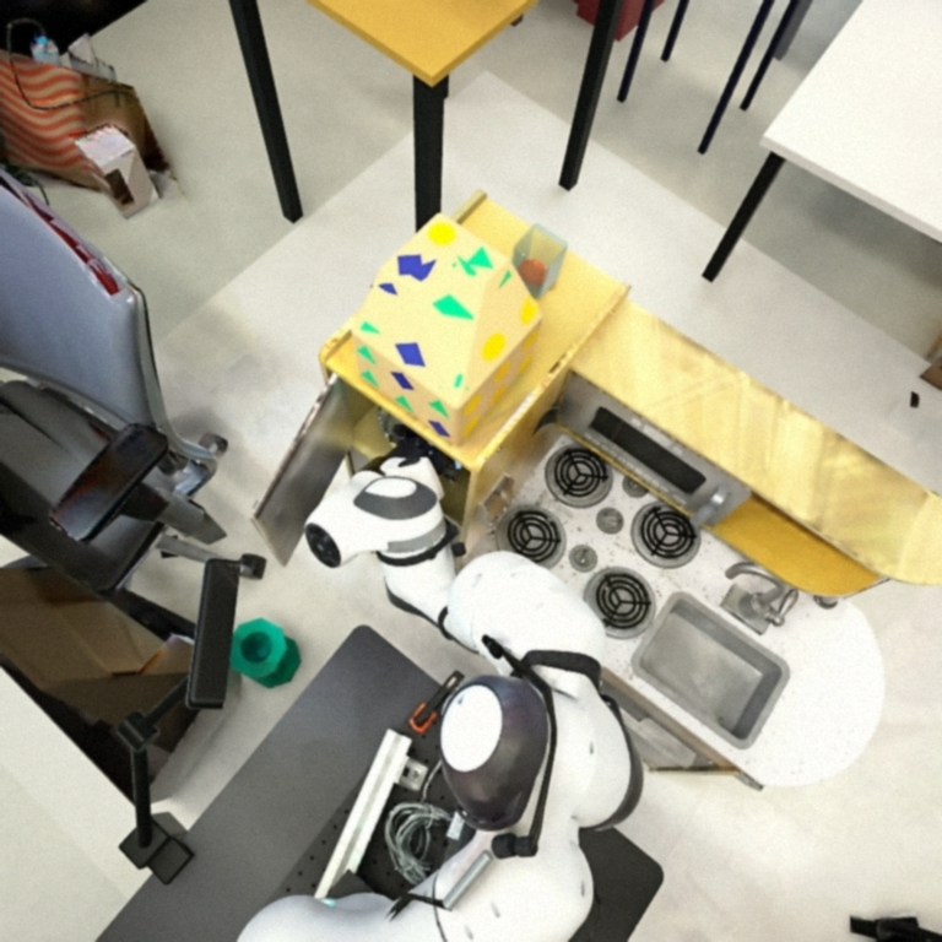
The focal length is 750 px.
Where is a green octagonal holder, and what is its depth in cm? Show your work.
Position in the image: (258, 650)
Endpoints: (250, 678), (279, 626)
Apparent size = √((279 − 250)² + (678 − 626)²) = 60 px
Physical size ≈ 12.6 cm
Depth = focal length × physical size / apparent size = 750 × 12.6 / 60 = 157.5 cm
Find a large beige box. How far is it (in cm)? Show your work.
Position in the image: (445, 340)
Endpoints: (393, 400), (500, 252)
Apparent size = √((500 − 393)² + (400 − 252)²) = 183 px
Physical size ≈ 24.1 cm
Depth = focal length × physical size / apparent size = 750 × 24.1 / 183 = 98.8 cm
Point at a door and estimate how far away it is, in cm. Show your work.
Position in the image: (279, 504)
Endpoints: (266, 542), (346, 395)
Apparent size = √((346 − 266)² + (542 − 395)²) = 167 px
Physical size ≈ 25.1 cm
Depth = focal length × physical size / apparent size = 750 × 25.1 / 167 = 112.7 cm
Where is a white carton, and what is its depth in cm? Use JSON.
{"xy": [115, 173], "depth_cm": 219.9}
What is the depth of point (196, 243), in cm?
232.5
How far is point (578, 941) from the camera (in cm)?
107.3
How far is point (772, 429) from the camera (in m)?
1.08
